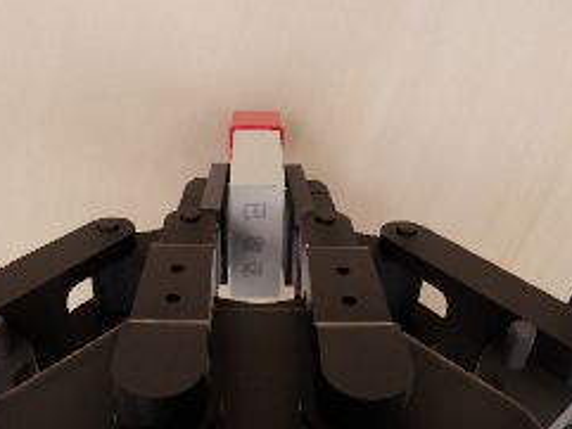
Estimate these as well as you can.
depth at point (x=131, y=95): 19.2 centimetres
depth at point (x=385, y=3): 18.3 centimetres
depth at point (x=179, y=105): 19.5 centimetres
depth at point (x=103, y=209): 21.2 centimetres
depth at point (x=153, y=155): 20.3 centimetres
depth at point (x=357, y=276): 8.6 centimetres
